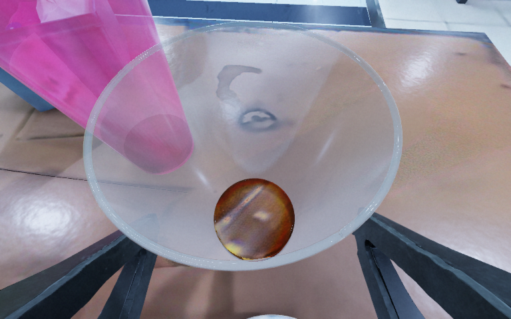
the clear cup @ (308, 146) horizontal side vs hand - Right
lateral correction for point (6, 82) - Left: 0.245 m
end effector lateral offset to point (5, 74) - Left: 0.241 m
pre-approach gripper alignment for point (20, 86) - Left: 0.240 m and up: 0.032 m
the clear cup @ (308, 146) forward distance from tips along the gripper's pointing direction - 0.032 m
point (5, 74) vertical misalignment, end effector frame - Up: 0.044 m
